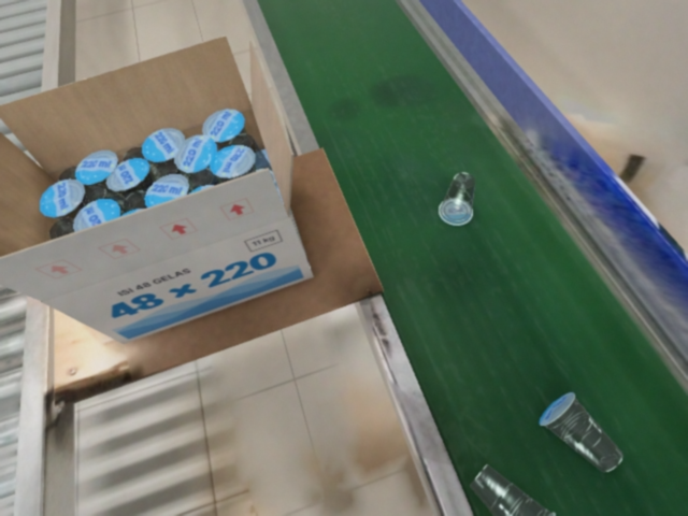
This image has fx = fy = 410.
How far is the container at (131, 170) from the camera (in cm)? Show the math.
True size ≈ 35.9 cm
Endpoints: (101, 73), (179, 324)
Size in the image = √((179 − 101)² + (324 − 73)²) = 263 px
Depth = focal length × true size ÷ size in the image = 410 × 35.9 ÷ 263 = 56.0 cm
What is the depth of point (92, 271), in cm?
47.3
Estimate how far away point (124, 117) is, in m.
0.575
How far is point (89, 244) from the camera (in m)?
0.429
